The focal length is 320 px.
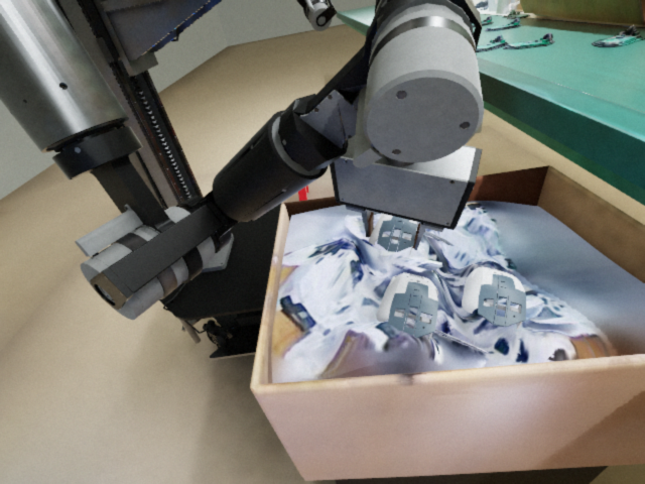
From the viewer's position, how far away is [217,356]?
3.157 ft

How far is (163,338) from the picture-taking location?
47.68 inches

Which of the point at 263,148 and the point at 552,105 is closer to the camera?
the point at 263,148

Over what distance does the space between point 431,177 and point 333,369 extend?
22.6 cm

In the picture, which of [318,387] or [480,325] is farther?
[480,325]

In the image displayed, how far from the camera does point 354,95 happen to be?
22.3cm

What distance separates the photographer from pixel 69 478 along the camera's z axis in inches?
34.39

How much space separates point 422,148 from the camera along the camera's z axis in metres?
0.167

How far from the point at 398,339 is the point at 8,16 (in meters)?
0.441

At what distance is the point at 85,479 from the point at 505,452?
1.050 metres

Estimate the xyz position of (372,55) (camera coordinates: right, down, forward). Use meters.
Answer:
(0.026, -0.097, 0.168)

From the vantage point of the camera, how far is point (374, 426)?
378mm

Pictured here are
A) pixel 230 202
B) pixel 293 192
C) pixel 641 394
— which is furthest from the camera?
pixel 641 394

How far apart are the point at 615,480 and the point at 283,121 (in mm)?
1012

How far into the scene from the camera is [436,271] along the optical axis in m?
0.524

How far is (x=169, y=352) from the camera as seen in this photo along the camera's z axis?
1155 mm

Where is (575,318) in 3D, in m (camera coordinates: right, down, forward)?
(0.314, 0.094, 0.397)

